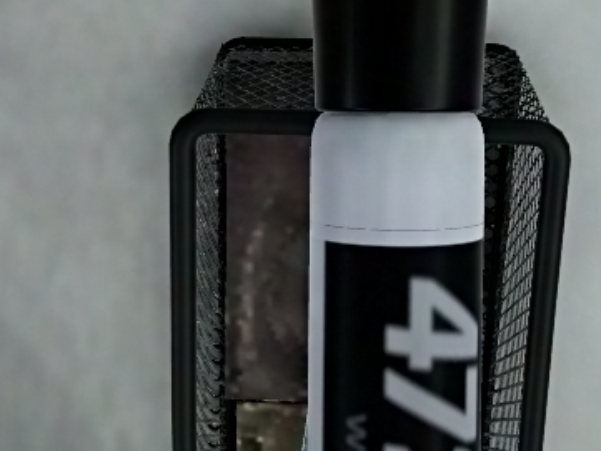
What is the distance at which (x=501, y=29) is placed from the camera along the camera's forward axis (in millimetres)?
205

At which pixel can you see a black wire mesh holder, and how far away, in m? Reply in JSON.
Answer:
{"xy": [183, 295], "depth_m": 0.162}

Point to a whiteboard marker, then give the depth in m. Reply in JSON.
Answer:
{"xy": [420, 346], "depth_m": 0.096}

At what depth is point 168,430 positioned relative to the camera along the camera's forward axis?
24.2cm

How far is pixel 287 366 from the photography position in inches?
8.63

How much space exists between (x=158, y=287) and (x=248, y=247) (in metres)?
0.029

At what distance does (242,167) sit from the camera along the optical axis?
20.5 centimetres

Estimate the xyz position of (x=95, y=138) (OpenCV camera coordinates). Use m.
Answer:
(-0.042, -0.018, 0.218)

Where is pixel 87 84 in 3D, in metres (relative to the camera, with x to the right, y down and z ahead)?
(-0.043, -0.029, 0.214)

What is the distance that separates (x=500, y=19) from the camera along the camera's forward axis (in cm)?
20.4

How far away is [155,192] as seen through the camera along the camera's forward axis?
221 mm

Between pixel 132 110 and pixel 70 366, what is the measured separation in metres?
0.062

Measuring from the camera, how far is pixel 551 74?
0.208 meters

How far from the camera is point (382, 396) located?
0.097 m
